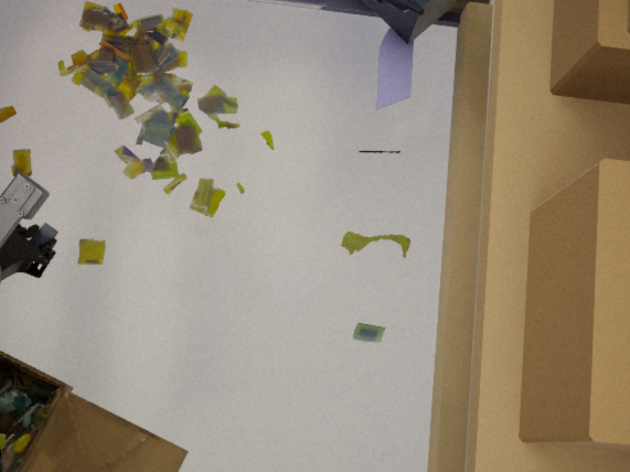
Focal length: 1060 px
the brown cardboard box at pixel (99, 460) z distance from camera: 142 cm
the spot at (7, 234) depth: 128 cm
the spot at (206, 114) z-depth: 159 cm
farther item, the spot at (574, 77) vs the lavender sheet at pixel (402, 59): the lavender sheet at pixel (402, 59)
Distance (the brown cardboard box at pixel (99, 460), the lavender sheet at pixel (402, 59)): 75 cm
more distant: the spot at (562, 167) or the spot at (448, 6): the spot at (448, 6)
